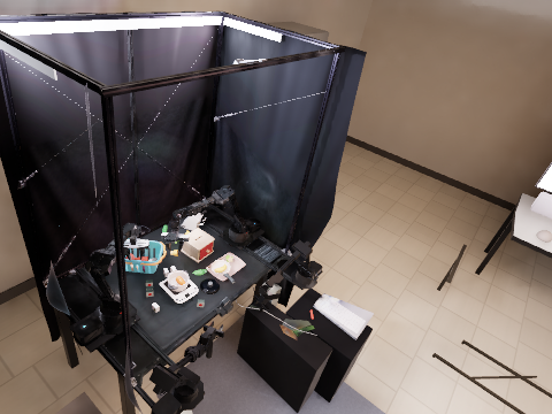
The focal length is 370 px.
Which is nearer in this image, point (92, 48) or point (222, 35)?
point (92, 48)

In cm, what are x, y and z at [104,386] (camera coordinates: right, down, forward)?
(-108.2, 113.2, 222.1)

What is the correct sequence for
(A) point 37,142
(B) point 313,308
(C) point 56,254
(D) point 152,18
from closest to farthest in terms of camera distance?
(A) point 37,142 → (D) point 152,18 → (C) point 56,254 → (B) point 313,308

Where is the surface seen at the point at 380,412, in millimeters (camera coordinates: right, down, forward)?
(680, 1352, 2466)

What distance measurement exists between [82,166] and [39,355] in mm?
1440

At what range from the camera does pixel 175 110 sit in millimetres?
2058

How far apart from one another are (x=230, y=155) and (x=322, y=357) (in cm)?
135.1

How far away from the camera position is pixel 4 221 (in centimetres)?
227.4

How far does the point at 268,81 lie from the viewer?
79.07 inches

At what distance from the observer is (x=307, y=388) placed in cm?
217.1

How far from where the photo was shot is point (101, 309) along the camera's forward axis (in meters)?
1.69

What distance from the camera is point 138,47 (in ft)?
5.57

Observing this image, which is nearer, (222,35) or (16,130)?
(16,130)

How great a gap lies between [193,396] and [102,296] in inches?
23.77

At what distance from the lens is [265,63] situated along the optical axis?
4.158 ft

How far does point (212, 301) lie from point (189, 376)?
527 mm

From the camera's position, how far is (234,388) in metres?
2.39
